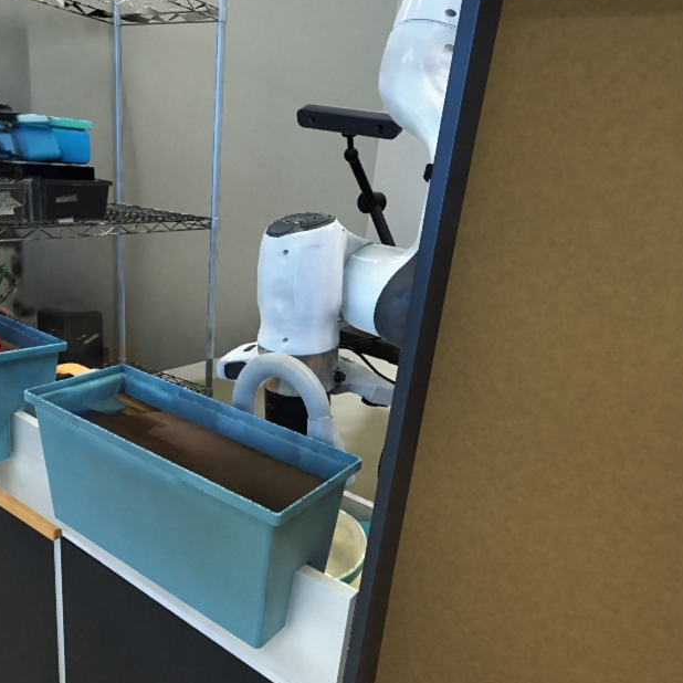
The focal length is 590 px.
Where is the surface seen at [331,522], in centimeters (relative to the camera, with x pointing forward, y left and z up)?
(42.1, 0.8, -13.0)

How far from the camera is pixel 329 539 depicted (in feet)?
1.409

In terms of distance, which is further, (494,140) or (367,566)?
(367,566)

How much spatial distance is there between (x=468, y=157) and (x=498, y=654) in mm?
298

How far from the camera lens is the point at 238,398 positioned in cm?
48.9

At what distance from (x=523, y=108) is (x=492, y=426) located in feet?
0.550

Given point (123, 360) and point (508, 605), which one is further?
point (123, 360)

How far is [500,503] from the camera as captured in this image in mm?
349

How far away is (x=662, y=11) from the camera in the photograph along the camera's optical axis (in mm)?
272

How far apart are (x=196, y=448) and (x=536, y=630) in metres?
0.266

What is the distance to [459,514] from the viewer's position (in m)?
0.365

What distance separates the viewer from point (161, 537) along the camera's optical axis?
0.414 m

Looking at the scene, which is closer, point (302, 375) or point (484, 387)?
point (484, 387)

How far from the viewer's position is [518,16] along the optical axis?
0.990 ft

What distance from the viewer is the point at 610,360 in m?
0.303

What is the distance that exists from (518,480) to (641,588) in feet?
0.265

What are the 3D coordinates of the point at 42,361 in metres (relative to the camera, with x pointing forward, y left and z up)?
(0.576, 0.298, -0.021)
